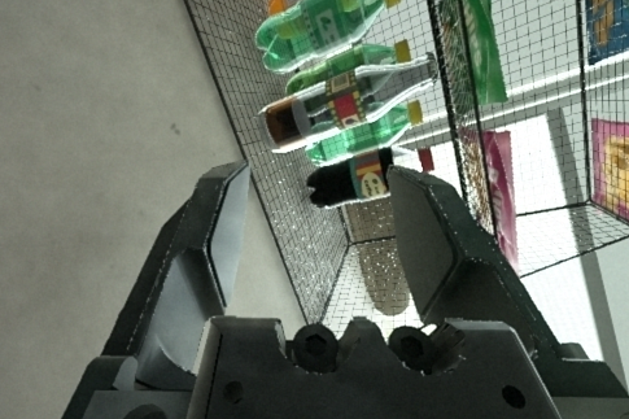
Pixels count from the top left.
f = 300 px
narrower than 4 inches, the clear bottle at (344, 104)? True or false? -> true
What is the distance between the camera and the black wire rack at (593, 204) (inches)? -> 16.2 inches
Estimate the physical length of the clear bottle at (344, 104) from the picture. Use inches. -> 6.8 inches
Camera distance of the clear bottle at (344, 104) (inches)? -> 11.1 inches
